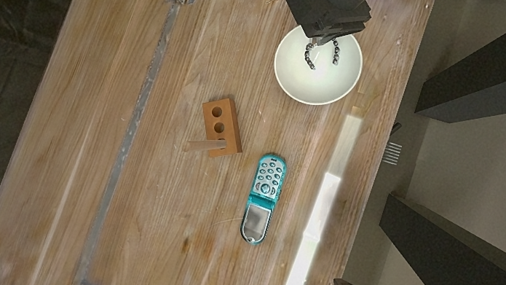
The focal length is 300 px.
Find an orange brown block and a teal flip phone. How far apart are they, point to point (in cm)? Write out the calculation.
Orange brown block: pixel (227, 116), depth ≈ 54.1 cm
Teal flip phone: pixel (261, 221), depth ≈ 52.5 cm
Gap across the image ≈ 19.1 cm
Depth gap = 54.1 − 52.5 = 1.6 cm
Straight-line distance = √(gap across the image² + depth gap²) = √(19.1² + 1.6²) = 19.2 cm
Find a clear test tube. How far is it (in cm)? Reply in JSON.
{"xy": [218, 143], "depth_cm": 51.1}
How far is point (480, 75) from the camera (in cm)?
79.3
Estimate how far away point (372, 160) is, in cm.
51.3
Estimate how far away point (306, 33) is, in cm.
36.0
